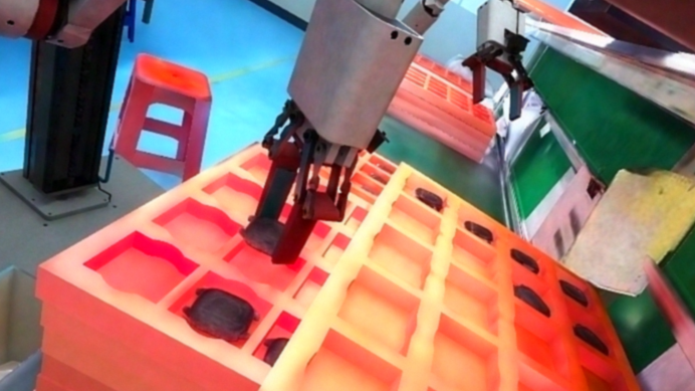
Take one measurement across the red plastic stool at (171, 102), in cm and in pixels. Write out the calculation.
Physical size ≈ 46.3 cm
Edge pixels: (151, 169), (182, 66)
Size in pixels = √((182 - 151)² + (169 - 66)²) = 108 px
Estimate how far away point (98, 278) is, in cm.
32.4
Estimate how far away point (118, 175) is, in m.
1.363
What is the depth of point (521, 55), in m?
0.817
